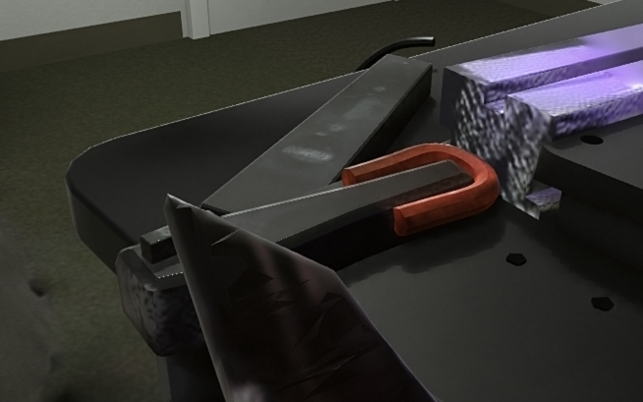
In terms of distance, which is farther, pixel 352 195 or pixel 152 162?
pixel 152 162

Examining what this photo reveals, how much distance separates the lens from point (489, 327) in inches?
6.53

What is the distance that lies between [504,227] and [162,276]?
9.3 centimetres

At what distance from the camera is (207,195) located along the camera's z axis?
297mm

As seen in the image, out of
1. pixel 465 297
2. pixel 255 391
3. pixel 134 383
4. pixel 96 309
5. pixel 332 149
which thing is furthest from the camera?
pixel 96 309

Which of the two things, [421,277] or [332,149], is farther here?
[332,149]

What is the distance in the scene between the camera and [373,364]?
12.2cm

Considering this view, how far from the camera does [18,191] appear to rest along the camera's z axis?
181.6cm

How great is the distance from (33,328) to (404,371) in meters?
1.362

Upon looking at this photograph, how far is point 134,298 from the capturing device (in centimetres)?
16.6

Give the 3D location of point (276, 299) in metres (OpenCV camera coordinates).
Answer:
(-0.007, 0.015, 0.119)

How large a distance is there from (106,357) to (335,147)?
1108 millimetres

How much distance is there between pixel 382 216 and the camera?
18.8cm

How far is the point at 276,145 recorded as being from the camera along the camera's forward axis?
296 millimetres

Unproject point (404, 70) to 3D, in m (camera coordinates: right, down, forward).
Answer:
(0.041, -0.064, 0.373)

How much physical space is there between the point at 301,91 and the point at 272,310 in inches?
11.21

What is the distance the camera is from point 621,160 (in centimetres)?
18.6

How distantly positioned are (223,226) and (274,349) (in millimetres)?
21

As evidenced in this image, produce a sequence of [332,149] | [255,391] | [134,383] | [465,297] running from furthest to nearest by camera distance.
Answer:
1. [134,383]
2. [332,149]
3. [465,297]
4. [255,391]

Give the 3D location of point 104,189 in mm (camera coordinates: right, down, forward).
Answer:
(-84, -5, 302)

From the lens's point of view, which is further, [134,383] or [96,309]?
[96,309]

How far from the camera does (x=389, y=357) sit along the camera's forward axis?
0.411 ft

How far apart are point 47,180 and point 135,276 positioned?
1.809 meters
